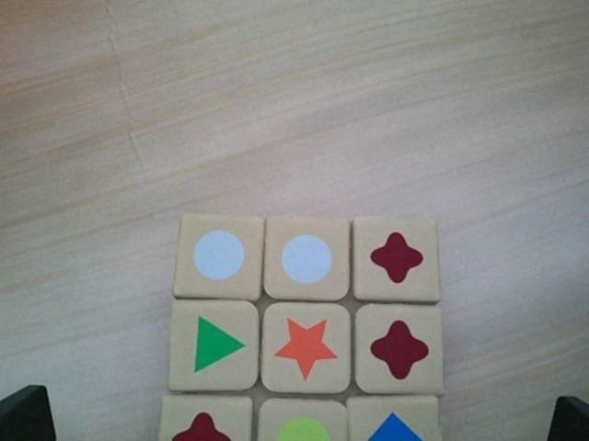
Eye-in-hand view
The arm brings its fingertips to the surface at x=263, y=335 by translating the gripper one centimetre to the left, zero centimetres up and two centimetres forward.
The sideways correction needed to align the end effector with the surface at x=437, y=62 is four centimetres to the right.
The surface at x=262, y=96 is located twelve centimetres from the end effector's fingertips.
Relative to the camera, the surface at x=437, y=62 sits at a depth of twenty-one centimetres.
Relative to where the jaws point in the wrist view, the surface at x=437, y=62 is four centimetres up.
